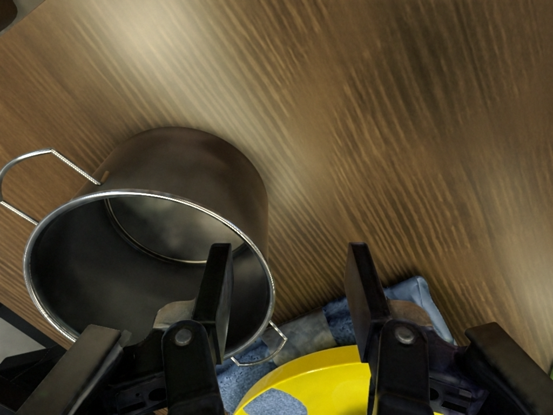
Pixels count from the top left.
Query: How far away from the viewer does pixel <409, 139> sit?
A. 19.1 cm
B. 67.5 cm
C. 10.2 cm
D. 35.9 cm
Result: A.
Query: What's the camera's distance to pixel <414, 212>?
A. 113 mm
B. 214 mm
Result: B.
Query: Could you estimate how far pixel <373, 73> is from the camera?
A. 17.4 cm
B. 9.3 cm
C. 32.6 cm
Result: A.
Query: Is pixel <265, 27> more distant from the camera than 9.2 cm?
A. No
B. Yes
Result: B.
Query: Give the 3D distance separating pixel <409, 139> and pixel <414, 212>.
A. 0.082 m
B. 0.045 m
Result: B.
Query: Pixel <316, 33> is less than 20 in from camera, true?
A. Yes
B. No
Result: A.
